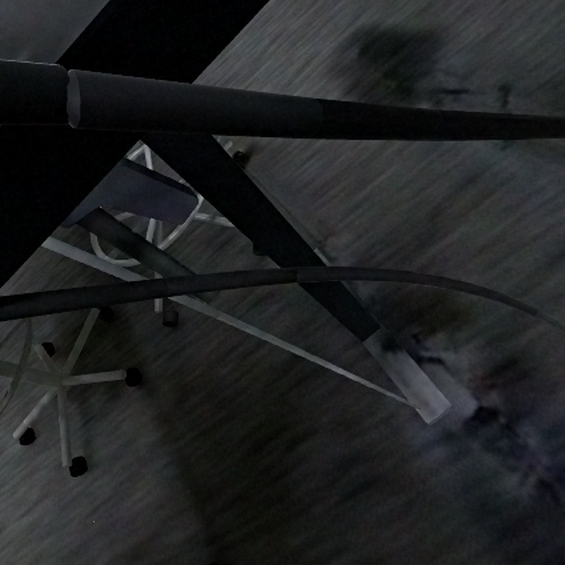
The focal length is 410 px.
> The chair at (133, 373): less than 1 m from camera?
No
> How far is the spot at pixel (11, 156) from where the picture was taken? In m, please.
0.052 m
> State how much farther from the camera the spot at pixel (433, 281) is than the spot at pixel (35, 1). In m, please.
0.093 m
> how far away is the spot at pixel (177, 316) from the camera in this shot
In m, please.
1.386 m
